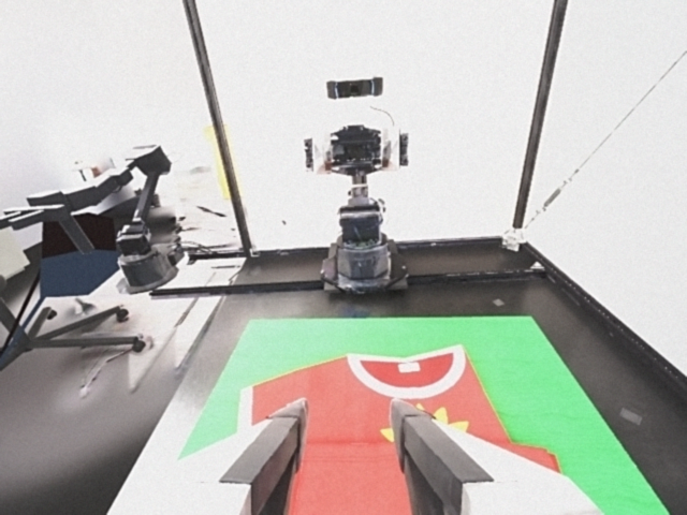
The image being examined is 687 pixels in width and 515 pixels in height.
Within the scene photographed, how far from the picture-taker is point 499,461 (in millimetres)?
80

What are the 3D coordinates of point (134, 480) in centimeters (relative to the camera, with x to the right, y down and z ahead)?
(-26.1, 27.9, 39.4)

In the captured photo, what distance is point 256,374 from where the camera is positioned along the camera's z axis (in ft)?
1.431

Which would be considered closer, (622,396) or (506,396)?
(506,396)

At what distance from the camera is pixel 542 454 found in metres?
0.302

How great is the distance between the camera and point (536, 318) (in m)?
0.597

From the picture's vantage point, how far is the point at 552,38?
652 millimetres

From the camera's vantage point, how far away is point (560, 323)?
1.899 feet

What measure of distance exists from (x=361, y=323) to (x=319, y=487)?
0.250 metres

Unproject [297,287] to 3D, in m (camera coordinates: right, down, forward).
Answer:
(-0.107, 0.069, 0.740)

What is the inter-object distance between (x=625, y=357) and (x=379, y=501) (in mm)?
472

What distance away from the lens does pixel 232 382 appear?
1.403 ft

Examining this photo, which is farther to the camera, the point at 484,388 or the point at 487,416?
the point at 484,388

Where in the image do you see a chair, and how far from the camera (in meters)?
(114, 340), 1.658 meters

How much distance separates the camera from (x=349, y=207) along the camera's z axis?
0.719 meters

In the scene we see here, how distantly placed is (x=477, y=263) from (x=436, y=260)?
0.099m

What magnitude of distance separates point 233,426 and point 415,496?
32.9cm

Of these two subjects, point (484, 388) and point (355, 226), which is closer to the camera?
point (484, 388)
